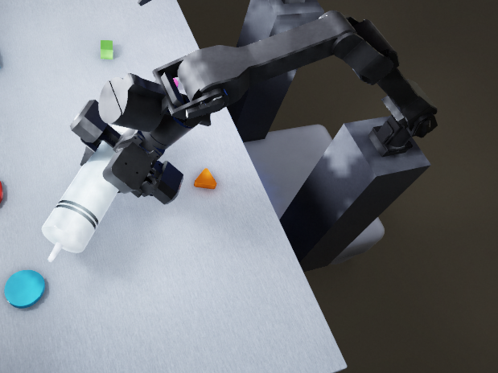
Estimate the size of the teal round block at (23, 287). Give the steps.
True span ≈ 5.6 cm
Endpoints: (11, 275), (37, 301)
Apparent span = sqrt((37 - 11)^2 + (301 - 275)^2) = 37 px
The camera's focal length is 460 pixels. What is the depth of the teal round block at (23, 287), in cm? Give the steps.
Distance from the camera = focal length * true span / apparent span = 460 * 5.6 / 37 = 69.6 cm
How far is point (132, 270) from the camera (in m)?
0.723
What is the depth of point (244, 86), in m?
0.581
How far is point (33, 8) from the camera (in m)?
1.015
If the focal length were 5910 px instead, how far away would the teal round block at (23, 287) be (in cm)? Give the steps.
Distance from the camera = focal length * true span / apparent span = 5910 * 5.6 / 37 = 894.5 cm
